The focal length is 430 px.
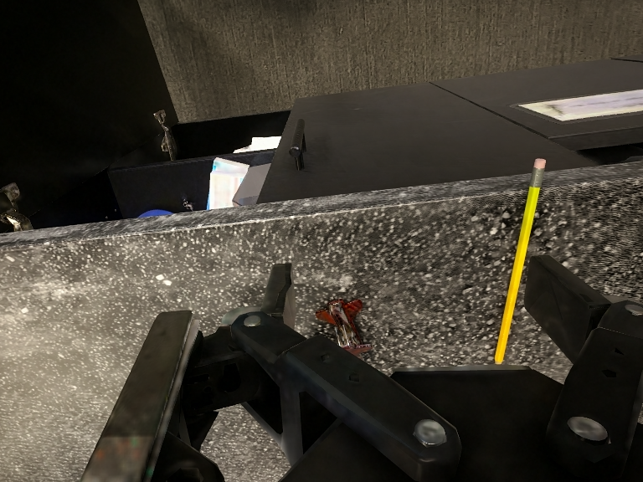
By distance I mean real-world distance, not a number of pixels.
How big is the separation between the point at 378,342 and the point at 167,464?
1.026 feet

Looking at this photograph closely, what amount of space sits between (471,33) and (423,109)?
1.587 ft

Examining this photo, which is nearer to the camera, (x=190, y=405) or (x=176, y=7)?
(x=190, y=405)

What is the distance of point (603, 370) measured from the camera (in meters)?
0.09

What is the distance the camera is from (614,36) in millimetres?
1046

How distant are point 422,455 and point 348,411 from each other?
1.6 cm

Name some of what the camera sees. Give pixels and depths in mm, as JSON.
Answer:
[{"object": "dark red staple remover", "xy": [341, 313], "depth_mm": 353}, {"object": "pencil", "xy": [530, 211], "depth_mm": 312}]

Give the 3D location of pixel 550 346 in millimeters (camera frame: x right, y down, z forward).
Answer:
(200, 92, 374)

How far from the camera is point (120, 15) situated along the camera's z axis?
837 millimetres

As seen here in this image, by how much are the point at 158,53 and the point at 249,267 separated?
94.0 cm

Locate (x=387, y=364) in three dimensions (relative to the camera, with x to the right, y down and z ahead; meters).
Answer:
(0.059, 0.110, 0.383)

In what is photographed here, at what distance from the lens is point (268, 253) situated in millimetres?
335

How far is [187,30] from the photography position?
1043 millimetres

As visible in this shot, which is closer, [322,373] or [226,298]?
[322,373]

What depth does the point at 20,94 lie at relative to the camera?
0.53 m

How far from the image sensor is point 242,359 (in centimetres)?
11.1

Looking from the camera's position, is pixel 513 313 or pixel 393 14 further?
pixel 393 14

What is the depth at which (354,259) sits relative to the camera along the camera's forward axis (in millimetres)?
337
